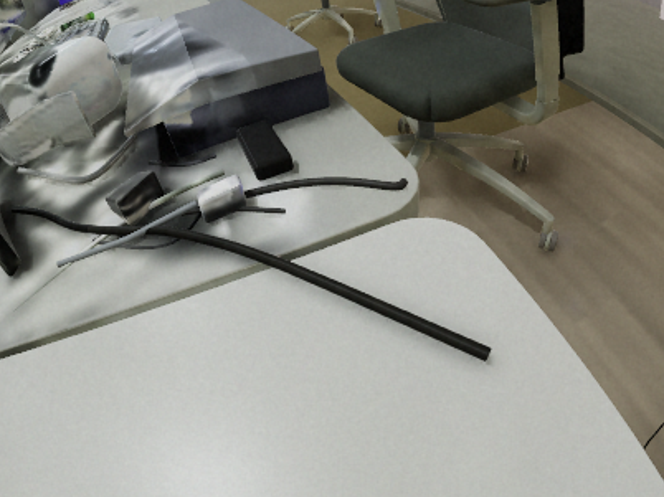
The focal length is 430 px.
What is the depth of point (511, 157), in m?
1.34
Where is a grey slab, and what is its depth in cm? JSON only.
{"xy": [208, 66], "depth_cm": 28.7}
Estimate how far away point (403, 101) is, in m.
0.91
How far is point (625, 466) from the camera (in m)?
0.10
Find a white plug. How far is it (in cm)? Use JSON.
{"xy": [215, 202], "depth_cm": 23.9}
